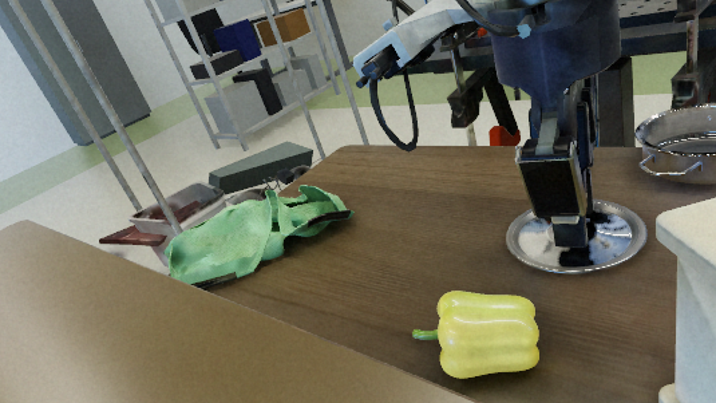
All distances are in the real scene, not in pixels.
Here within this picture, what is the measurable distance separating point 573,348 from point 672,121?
0.273m

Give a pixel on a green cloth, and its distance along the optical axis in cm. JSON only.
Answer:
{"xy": [213, 247], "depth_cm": 47.6}

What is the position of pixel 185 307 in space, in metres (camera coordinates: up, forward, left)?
(-0.047, 0.207, 0.076)

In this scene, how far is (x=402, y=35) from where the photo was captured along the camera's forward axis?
274 mm

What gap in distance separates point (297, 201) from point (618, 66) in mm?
441

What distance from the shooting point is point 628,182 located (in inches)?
16.26

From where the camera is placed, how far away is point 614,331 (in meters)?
0.286

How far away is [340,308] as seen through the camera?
380 millimetres

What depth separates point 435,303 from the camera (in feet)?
1.158

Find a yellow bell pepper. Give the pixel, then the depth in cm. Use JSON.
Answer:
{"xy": [482, 348], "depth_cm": 26.6}

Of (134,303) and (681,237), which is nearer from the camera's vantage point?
(681,237)

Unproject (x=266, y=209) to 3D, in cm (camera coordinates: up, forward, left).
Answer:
(-0.9, 51.0, 9.9)

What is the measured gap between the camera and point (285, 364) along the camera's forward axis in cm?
15.8

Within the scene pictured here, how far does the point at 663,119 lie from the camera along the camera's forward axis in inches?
17.17

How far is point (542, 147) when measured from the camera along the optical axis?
0.278 m

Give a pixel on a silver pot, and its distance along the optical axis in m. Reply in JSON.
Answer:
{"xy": [709, 130], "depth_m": 0.433}

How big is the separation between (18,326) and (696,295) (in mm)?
315

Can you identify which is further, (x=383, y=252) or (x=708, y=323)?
(x=383, y=252)

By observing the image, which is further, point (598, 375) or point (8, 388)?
point (598, 375)

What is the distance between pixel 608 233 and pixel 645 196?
63 mm
